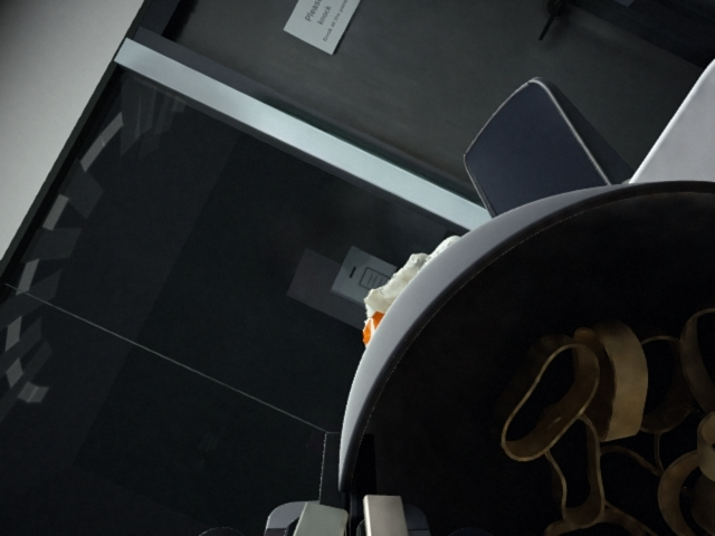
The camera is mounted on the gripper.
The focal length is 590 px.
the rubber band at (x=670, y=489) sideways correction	4.4 inches to the right
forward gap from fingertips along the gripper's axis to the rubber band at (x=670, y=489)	0.8 inches
